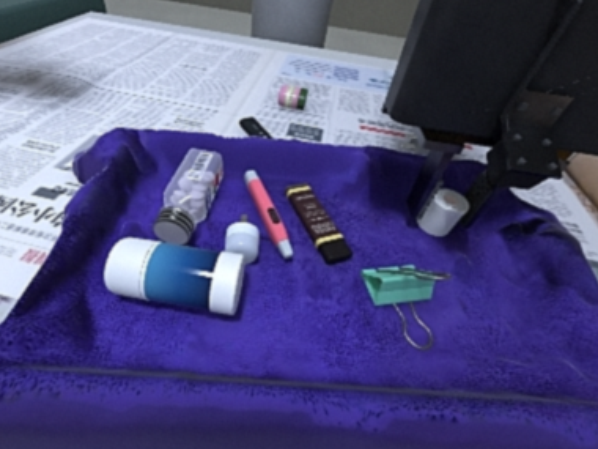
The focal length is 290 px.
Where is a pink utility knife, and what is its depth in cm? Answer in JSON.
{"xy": [254, 188], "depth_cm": 24.7}
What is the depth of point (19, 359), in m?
0.14
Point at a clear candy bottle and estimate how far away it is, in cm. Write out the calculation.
Position in the image: (195, 172)
Edge pixels: (174, 173), (214, 193)
Span in pixels = sqrt((214 - 174)^2 + (193 - 173)^2) = 45 px
True span: about 3.5 cm
Depth = focal length * true span / span in pixels = 290 * 3.5 / 45 = 22.6 cm
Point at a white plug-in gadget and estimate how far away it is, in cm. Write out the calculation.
Position in the image: (236, 237)
Edge pixels: (230, 227), (257, 254)
Span in pixels = sqrt((257 - 230)^2 + (254 - 227)^2) = 38 px
True span: about 2.8 cm
Depth = focal length * true span / span in pixels = 290 * 2.8 / 38 = 21.4 cm
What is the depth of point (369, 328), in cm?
18.8
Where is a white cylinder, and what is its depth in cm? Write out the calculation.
Position in the image: (447, 218)
Edge pixels: (426, 231), (458, 194)
Span in pixels = sqrt((458 - 426)^2 + (231 - 194)^2) = 49 px
True span: about 3.9 cm
Depth = focal length * true span / span in pixels = 290 * 3.9 / 49 = 23.1 cm
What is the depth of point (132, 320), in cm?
17.8
